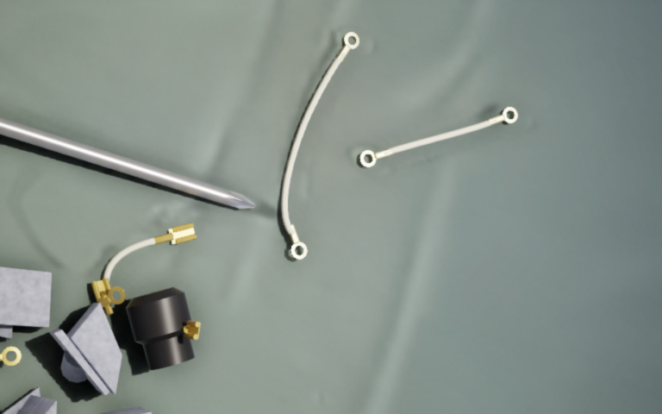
<question>Need depth of the grey switch @ x=90, y=354 from the camera. I need it in meters.</question>
<answer>About 0.453 metres.</answer>
<question>What's the distance to the long white wire @ x=308, y=116 from the camera position? I need it in meters.</question>
<answer>Estimated at 0.505 metres.</answer>
<question>At what distance from the camera does the short white wire @ x=460, y=130 appear? I need it in meters.</question>
<answer>Around 0.524 metres.</answer>
<question>Depth of the point at x=303, y=138 from the viewer? I need it in meters.</question>
<answer>Estimated at 0.507 metres.</answer>
<question>Give me the depth of the point at x=631, y=202. I need it in meters.</question>
<answer>Approximately 0.549 metres.</answer>
<question>Checking: how far is the long white wire @ x=308, y=116 from the point at x=582, y=13? I need it in meters.</question>
<answer>It comes to 0.138 metres.</answer>
<question>Need depth of the point at x=446, y=348 from the camera. I need it in meters.</question>
<answer>Roughly 0.518 metres from the viewpoint.</answer>
